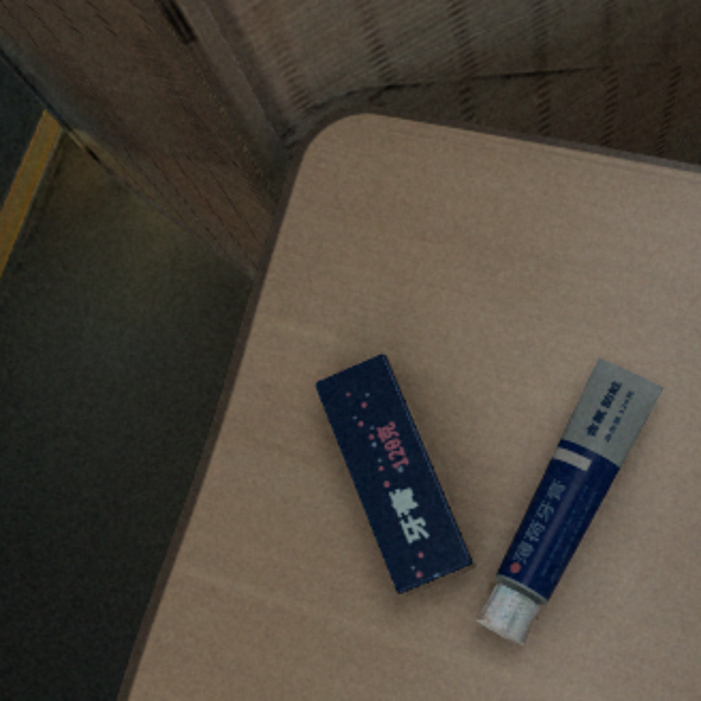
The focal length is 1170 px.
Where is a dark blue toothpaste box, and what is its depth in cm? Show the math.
Pixel: (379, 454)
Edge pixels: (349, 368), (438, 583)
Span in the image = √((438 - 349)² + (583 - 368)²) = 233 px
Real span ≈ 14.5 cm
Depth = focal length × real span / span in the image = 1170 × 14.5 / 233 = 72.8 cm
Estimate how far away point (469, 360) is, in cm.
77.7
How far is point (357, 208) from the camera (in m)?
0.818
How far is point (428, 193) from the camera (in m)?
0.811
